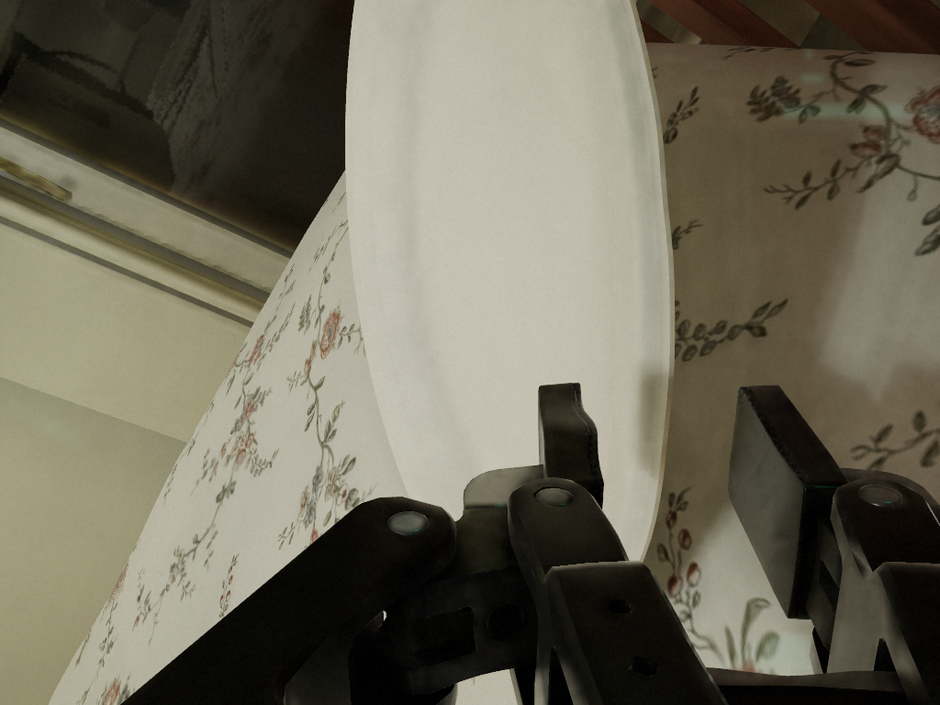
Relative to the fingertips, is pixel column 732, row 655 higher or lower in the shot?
lower
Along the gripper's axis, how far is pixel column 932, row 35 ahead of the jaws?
approx. 7.2 inches
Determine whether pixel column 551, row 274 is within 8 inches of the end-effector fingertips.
yes
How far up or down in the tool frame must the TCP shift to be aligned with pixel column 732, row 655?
2.7 inches down
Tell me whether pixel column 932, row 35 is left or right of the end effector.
right
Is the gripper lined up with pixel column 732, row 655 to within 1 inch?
no
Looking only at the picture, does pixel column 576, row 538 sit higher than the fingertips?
no
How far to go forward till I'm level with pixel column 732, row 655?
approx. 1.2 inches
